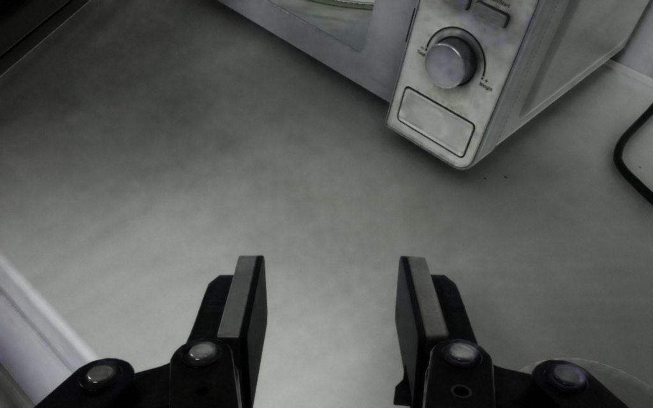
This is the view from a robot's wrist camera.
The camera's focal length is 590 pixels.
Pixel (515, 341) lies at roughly 33.7 cm from the camera.
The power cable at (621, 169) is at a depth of 46.7 cm.
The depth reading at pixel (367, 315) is 33.4 cm.
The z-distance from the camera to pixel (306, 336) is 31.7 cm.
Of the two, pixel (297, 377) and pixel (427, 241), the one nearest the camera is pixel (297, 377).
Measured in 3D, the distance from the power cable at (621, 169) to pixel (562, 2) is 16.6 cm.
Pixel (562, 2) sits 36.5 cm from the camera.
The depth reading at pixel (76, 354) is 30.0 cm.
